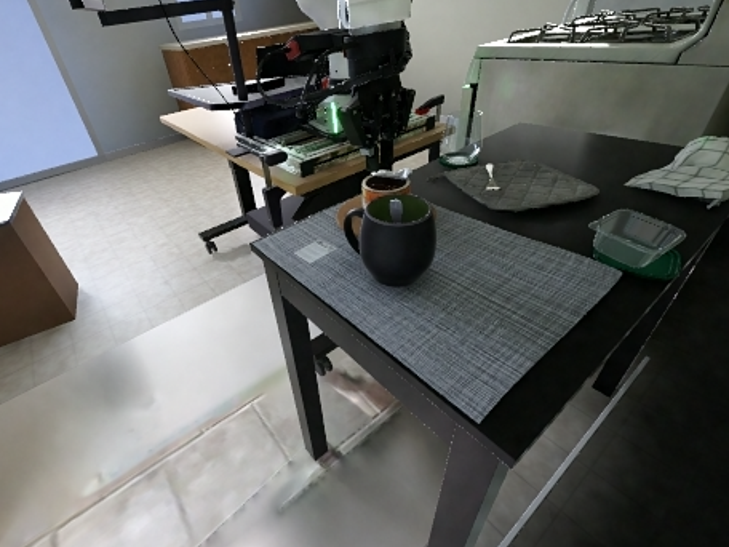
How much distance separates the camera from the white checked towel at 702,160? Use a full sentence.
Seen from the camera, the white checked towel at 702,160 lies at a depth of 77.4 cm.

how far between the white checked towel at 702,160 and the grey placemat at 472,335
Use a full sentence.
Between the white checked towel at 702,160 and the grey placemat at 472,335, the distance is 65.0 cm.

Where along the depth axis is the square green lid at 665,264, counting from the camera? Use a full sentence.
The distance from the camera to the square green lid at 665,264 is 56.5 cm.

